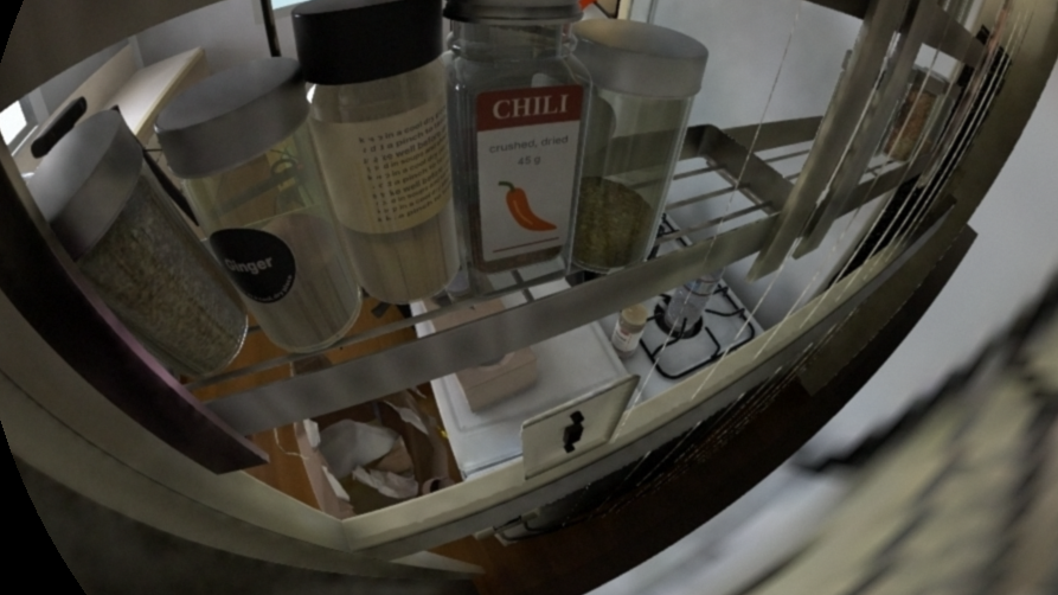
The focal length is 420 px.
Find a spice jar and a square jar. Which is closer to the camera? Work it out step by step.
Spice jar: pixel (414, 241), depth ≈ 12.7 cm
Square jar: pixel (495, 80), depth ≈ 10.0 cm
Compare the depths: 10.0 < 12.7
Closer to the camera: square jar
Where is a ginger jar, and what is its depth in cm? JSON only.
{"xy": [260, 231], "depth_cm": 8.5}
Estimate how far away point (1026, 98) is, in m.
0.63
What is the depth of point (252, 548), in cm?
14.2
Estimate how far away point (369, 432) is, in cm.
65.1
